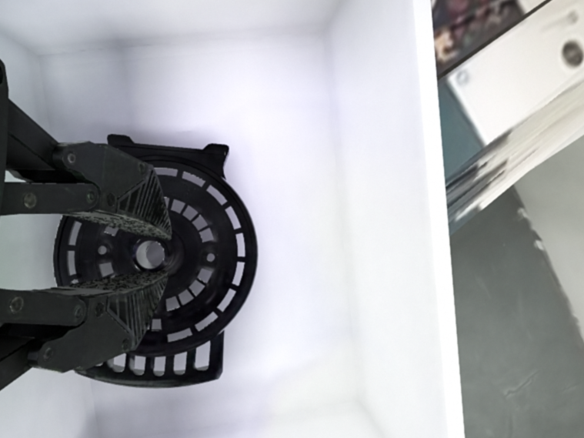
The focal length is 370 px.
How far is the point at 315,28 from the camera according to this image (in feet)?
0.80

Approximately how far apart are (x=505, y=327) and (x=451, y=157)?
4.731 feet

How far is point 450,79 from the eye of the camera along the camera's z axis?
28.8 centimetres

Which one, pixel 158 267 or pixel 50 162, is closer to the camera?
pixel 50 162

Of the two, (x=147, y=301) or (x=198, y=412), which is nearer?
(x=147, y=301)

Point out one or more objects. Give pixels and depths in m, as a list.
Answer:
- black fan motor cover (208, 168): 0.214 m

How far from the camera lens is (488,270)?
1446 mm

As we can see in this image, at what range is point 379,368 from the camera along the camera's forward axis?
0.24 metres

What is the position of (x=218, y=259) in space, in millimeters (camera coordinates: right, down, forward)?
(-43, 23, 210)

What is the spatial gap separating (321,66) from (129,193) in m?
0.16

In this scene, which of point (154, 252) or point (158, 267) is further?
point (154, 252)

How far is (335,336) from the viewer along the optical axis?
0.27 m

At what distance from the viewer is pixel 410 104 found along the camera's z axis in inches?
6.58

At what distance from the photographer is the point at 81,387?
0.23 metres

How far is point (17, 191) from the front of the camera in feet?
0.29

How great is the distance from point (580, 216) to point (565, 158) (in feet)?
0.70

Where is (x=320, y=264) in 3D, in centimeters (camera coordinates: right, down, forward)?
(1.9, 3.1, 26.1)
